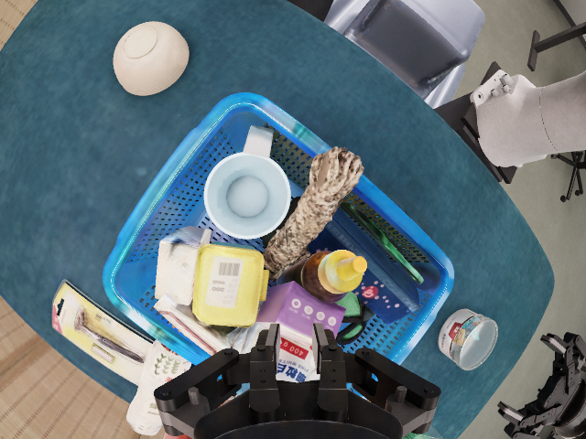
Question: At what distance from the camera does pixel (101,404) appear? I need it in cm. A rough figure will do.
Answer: About 68cm

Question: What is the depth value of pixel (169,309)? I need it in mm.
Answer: About 255mm

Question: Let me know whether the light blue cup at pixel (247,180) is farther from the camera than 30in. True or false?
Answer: False

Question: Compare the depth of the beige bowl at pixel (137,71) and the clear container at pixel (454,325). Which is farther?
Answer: The clear container

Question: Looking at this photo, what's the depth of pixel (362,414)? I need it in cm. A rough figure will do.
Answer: About 9cm

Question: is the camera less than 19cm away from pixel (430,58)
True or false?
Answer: False

